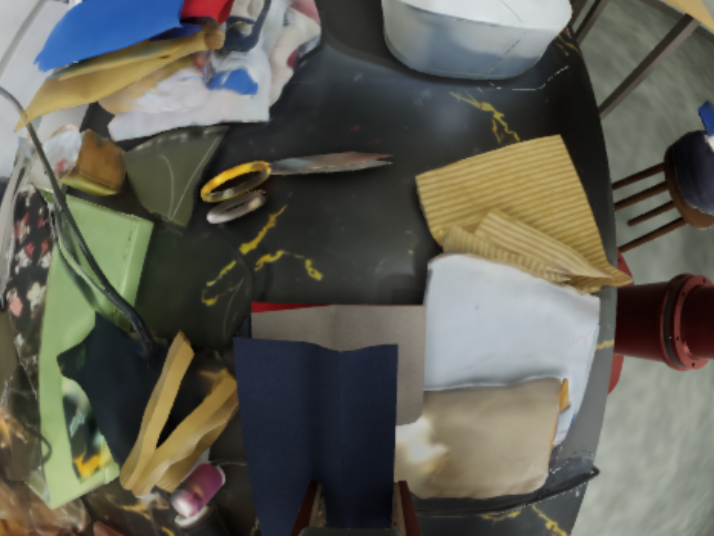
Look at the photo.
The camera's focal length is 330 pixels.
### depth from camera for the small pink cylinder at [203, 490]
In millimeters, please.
221 mm

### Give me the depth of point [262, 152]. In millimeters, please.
293 mm

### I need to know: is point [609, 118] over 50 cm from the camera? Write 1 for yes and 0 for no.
1

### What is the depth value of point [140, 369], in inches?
10 in

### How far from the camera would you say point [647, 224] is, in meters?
0.98 m

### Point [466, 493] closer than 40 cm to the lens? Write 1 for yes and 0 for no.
1

